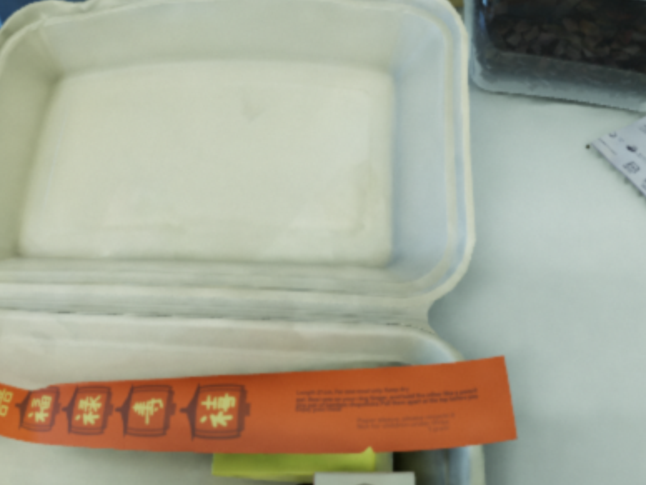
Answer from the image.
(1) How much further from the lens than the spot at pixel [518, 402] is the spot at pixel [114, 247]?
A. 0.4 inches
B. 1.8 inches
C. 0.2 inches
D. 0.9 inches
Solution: B
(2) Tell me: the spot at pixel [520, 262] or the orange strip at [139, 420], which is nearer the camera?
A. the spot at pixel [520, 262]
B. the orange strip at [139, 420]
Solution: B
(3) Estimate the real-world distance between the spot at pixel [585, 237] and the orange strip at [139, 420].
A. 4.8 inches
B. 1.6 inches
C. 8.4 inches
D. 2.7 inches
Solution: C
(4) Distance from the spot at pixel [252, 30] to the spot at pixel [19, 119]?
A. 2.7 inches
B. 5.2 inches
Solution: B
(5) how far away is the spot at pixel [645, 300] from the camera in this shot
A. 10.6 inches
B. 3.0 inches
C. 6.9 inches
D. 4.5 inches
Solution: C
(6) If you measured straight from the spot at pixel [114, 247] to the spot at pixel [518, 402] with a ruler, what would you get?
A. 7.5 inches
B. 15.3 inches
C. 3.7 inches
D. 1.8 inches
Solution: A
